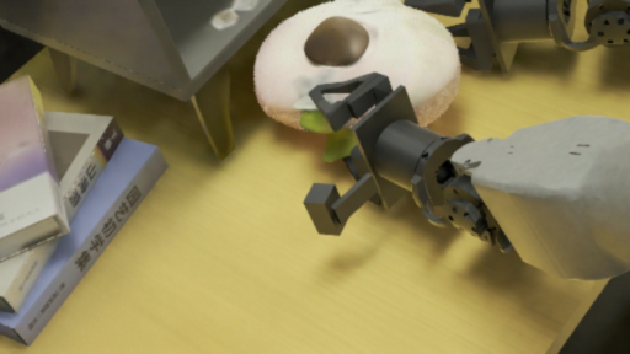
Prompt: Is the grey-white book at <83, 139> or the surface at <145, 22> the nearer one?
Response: The surface at <145, 22>

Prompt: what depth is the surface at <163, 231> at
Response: 998 mm

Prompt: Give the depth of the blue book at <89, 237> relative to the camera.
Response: 977 mm

